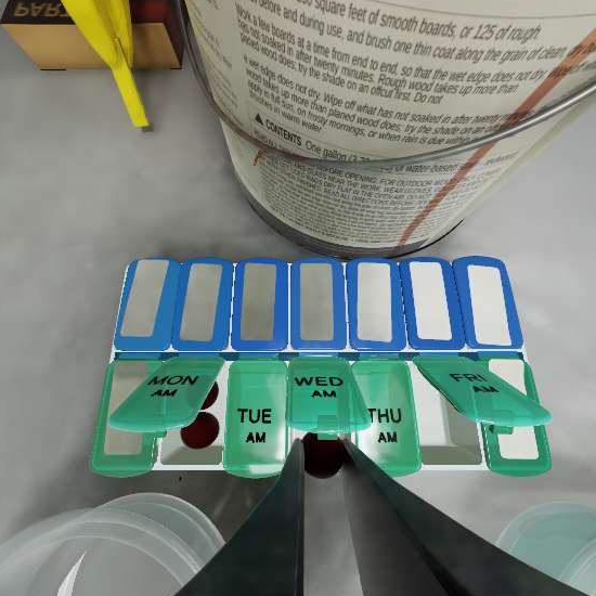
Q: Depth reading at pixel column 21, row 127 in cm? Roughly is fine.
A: Approximately 18 centimeters
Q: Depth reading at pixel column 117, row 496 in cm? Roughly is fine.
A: Approximately 14 centimeters
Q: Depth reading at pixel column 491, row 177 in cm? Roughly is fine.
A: Approximately 10 centimeters
